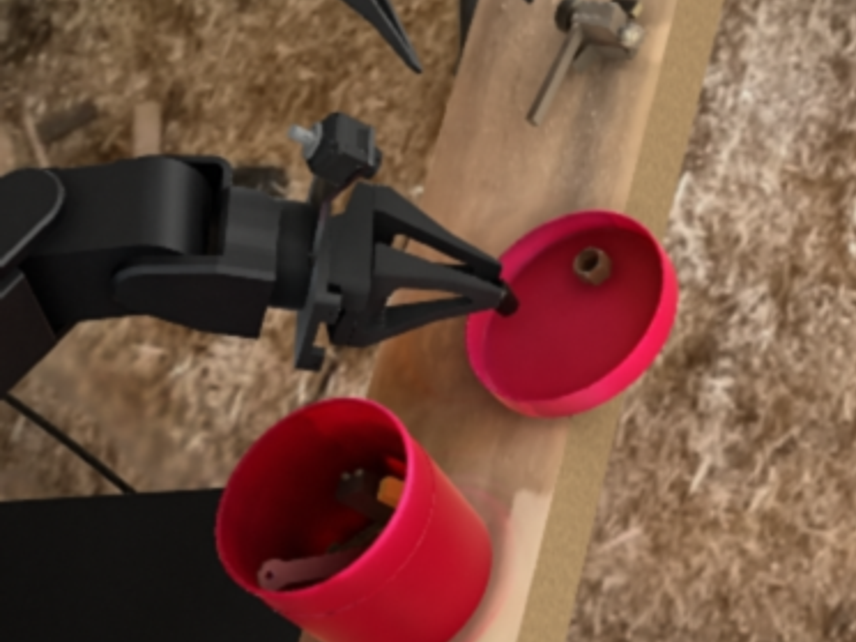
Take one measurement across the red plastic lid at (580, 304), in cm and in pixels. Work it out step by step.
Actual size ~ 11.9 cm
Edges: (492, 393), (651, 234)
Size in pixels = sqrt((651 - 492)**2 + (393 - 234)**2) = 225 px
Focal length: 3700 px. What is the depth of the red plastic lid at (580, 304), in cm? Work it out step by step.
Distance = focal length * actual size / size in pixels = 3700 * 11.9 / 225 = 195.7 cm
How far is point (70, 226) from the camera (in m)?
1.867
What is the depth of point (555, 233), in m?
1.986
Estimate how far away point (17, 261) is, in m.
1.853
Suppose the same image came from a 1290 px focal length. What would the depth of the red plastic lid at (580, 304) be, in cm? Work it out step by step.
Distance = focal length * actual size / size in pixels = 1290 * 11.9 / 225 = 68.2 cm
